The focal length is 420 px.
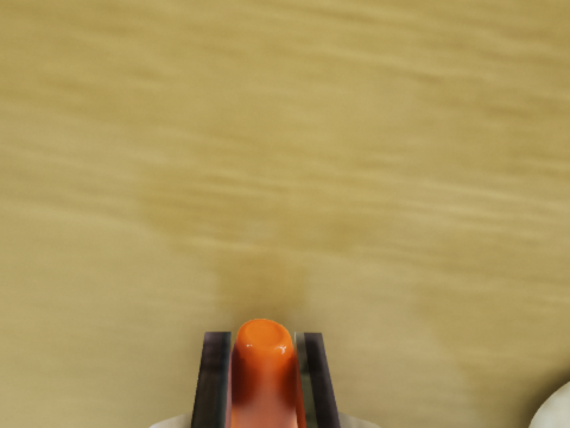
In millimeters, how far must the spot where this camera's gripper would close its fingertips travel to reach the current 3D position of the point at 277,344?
17

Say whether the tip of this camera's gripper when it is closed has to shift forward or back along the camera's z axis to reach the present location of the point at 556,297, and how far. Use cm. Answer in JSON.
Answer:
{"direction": "forward", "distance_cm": 1.9}

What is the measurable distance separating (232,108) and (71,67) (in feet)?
0.13

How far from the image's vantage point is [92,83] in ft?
0.33

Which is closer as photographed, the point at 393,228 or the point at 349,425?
the point at 349,425

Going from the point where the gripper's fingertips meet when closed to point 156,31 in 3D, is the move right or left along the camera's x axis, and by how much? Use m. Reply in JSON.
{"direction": "left", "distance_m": 0.024}

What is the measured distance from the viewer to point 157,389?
0.15 meters

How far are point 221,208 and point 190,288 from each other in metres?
0.03

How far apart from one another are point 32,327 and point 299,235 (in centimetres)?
9.3

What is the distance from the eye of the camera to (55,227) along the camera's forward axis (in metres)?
0.12

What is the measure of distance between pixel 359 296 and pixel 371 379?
0.04m

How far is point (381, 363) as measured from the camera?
0.488ft

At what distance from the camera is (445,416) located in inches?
6.42

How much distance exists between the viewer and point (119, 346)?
138 millimetres

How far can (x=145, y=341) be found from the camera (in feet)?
0.45

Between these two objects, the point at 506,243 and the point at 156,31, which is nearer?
the point at 156,31

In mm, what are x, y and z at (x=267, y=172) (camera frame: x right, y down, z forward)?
(-5, -11, 114)

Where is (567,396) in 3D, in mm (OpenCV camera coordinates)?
(95, 62, 150)

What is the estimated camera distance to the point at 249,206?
0.12 m

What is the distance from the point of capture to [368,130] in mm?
111

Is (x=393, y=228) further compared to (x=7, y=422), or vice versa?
(x=7, y=422)

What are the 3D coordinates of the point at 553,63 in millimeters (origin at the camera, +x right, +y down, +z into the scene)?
(65, -36, 107)

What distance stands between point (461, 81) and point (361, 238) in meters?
0.05

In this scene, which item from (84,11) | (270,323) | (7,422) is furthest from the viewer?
(7,422)

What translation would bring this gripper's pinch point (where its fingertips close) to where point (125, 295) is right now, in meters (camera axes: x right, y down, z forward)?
(-0.044, -0.016, 0.007)

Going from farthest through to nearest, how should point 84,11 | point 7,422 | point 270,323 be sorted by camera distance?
point 7,422, point 270,323, point 84,11

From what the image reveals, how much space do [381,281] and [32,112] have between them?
10.9cm
